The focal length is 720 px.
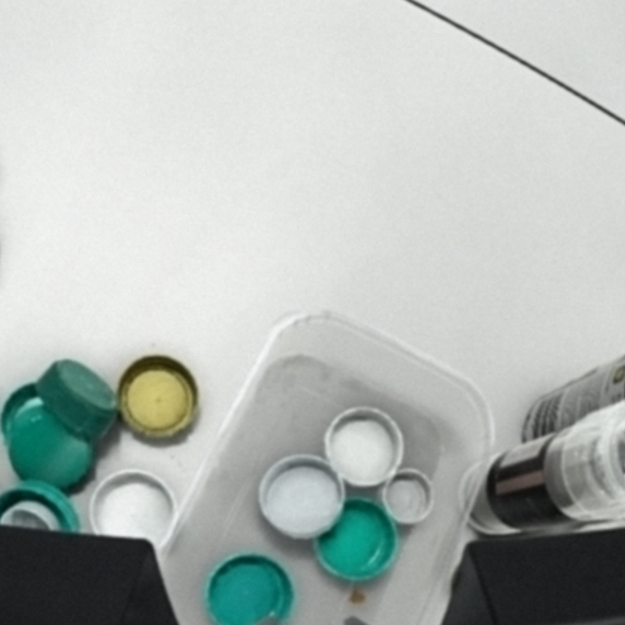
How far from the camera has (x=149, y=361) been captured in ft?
1.15

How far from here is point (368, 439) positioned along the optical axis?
0.37 metres

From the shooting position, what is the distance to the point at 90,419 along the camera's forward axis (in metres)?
0.31

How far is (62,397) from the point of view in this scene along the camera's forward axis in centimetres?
30.5

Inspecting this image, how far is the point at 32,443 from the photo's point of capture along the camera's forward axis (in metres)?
0.30

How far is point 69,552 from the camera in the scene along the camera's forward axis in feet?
0.15

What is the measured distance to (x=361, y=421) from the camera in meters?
0.37

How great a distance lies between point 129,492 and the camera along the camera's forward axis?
33.3 centimetres

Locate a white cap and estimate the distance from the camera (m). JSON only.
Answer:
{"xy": [352, 452], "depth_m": 0.364}
